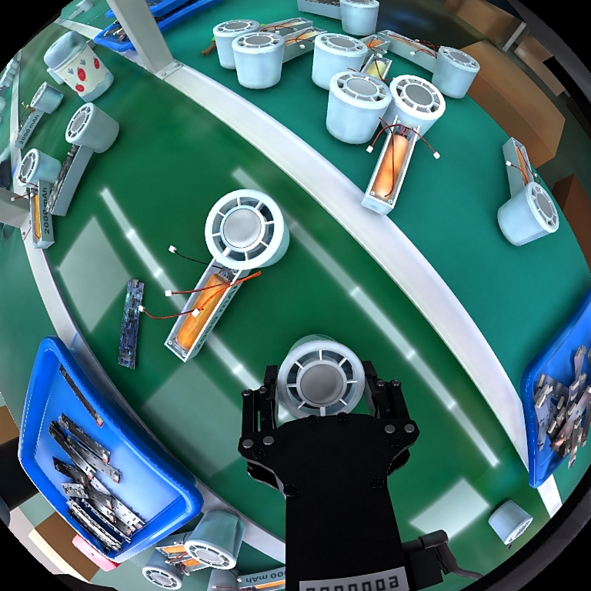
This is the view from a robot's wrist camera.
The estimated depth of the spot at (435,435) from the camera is 22.1 centimeters.
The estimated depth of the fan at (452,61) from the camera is 17.1 centimeters.
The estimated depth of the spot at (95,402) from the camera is 18.0 centimeters.
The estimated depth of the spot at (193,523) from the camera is 21.6 centimeters.
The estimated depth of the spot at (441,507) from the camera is 21.6 centimeters.
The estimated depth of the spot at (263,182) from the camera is 23.5 centimeters.
